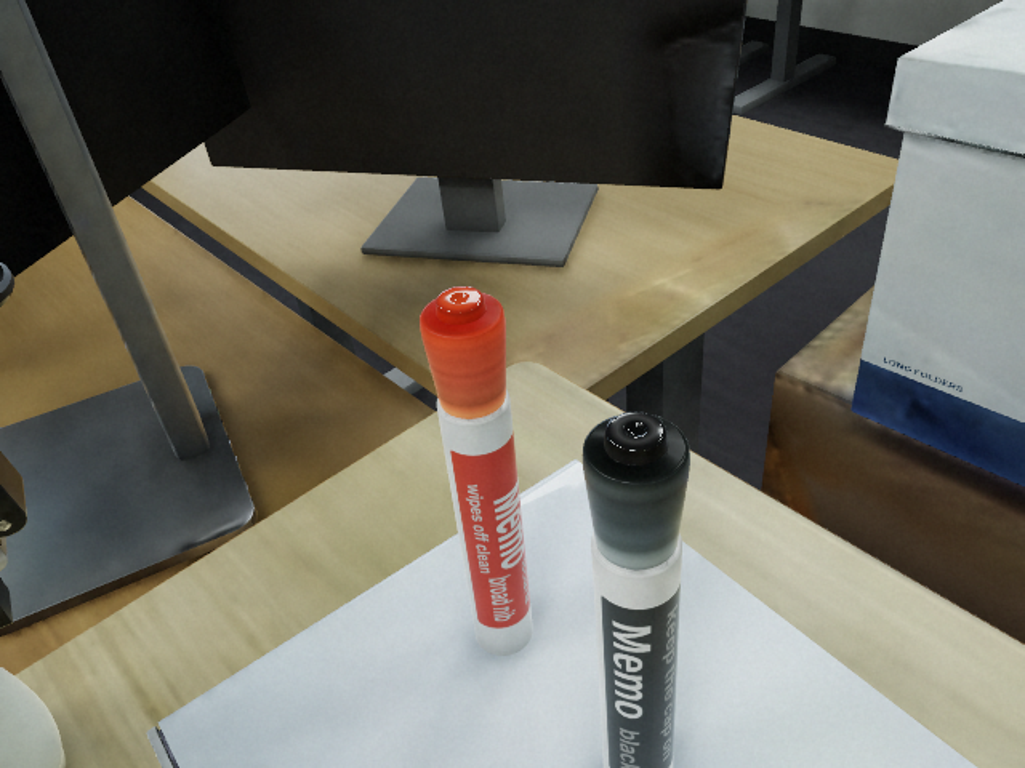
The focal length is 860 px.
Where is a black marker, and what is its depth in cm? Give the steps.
Pixel: (638, 636)
Endpoints: (597, 649), (677, 649)
Apparent size = 677 - 597 = 80 px
True size: about 1.6 cm
Distance = focal length * true size / apparent size = 860 * 1.6 / 80 = 17.2 cm
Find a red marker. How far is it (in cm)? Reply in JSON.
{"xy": [479, 452], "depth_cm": 20.1}
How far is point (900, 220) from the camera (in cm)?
62.0
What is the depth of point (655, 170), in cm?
77.3
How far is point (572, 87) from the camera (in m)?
0.741
